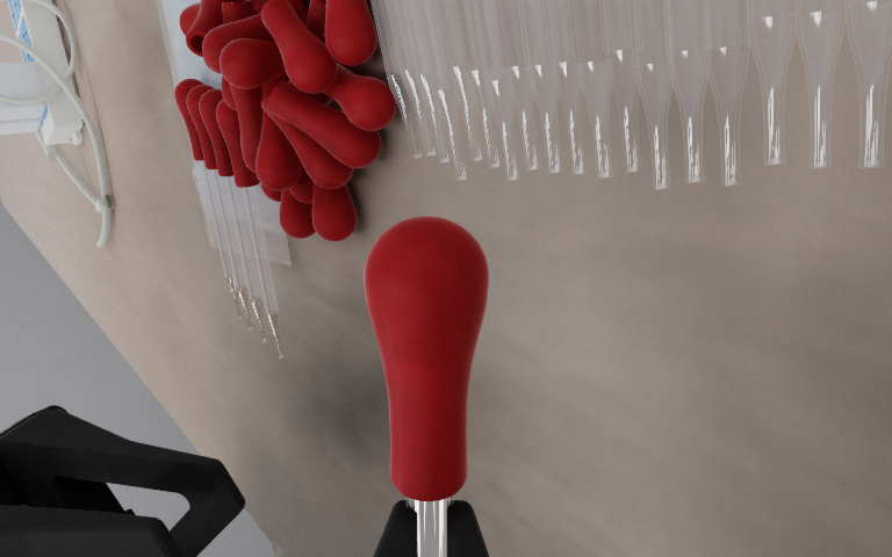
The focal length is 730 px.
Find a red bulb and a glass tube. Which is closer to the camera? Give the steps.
Red bulb: pixel (330, 204), depth ≈ 24.8 cm
Glass tube: pixel (718, 16), depth ≈ 12.3 cm
Comparison: 12.3 < 24.8
Closer to the camera: glass tube
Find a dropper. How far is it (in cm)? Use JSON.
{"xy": [446, 277], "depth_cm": 8.3}
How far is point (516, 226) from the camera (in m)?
0.190
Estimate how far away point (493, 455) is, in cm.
22.2
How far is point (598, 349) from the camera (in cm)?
17.5
